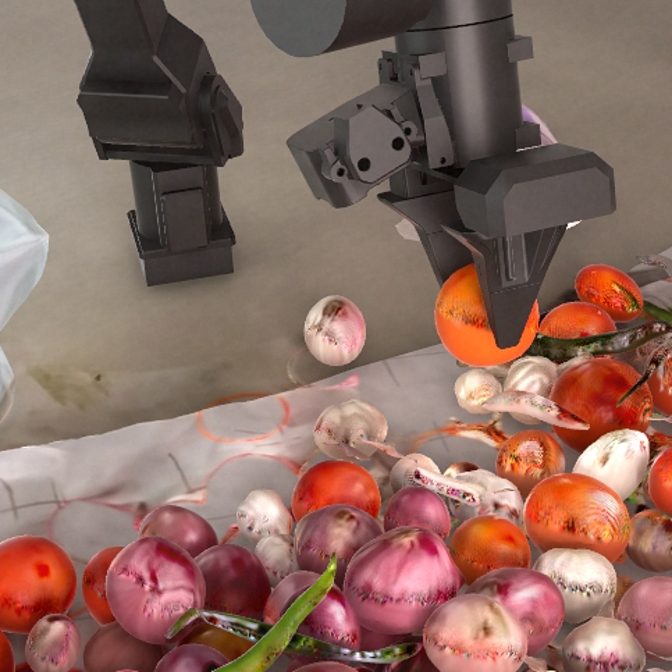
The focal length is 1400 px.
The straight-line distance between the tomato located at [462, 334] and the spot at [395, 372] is 15.3 centimeters.
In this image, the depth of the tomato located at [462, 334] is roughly 68.8 centimeters.
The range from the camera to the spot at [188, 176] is 89.8 centimeters.
